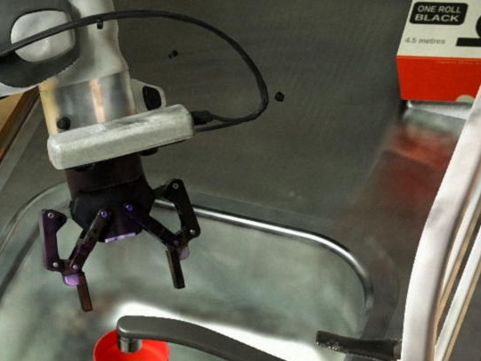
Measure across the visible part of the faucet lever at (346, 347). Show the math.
True size ≈ 6.7 cm
Edges: (318, 344), (393, 352)
Size in pixels = √((393 - 318)² + (352 - 344)²) = 75 px
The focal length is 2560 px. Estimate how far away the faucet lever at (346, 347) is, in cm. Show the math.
Distance = focal length × true size / size in pixels = 2560 × 6.7 / 75 = 228.7 cm
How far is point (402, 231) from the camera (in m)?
2.53
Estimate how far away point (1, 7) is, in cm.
234.8
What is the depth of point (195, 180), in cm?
259.5
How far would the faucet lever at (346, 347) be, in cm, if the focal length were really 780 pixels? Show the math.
Distance = focal length × true size / size in pixels = 780 × 6.7 / 75 = 69.7 cm
